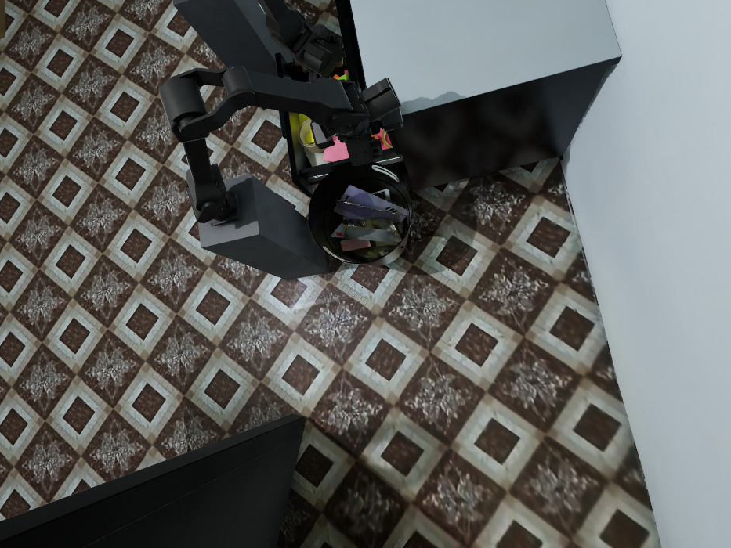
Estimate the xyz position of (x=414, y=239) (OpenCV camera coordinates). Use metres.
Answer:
(0.152, -0.107, 1.538)

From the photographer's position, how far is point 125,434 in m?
1.627

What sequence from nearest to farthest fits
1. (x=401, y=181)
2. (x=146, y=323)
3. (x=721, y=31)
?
(x=721, y=31) < (x=401, y=181) < (x=146, y=323)

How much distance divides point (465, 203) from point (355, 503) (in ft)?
3.160

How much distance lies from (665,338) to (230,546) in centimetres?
105.9

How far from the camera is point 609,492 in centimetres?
132.4

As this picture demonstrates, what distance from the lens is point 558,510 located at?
134.1 centimetres

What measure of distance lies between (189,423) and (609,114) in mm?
1473

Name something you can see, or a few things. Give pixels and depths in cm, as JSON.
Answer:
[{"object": "grey packaging", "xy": [358, 232], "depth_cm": 137.2}]

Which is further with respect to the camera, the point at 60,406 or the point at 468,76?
the point at 60,406

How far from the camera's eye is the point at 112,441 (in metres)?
1.633

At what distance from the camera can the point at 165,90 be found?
0.692 meters

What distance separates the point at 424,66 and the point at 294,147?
17.67 inches

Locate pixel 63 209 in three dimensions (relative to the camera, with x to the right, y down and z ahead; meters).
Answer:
(-1.130, -0.242, 1.823)

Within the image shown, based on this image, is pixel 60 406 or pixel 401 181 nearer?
pixel 401 181

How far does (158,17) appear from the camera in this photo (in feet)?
6.144

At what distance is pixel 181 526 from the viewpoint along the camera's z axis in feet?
2.919

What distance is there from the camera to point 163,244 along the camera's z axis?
1711 millimetres
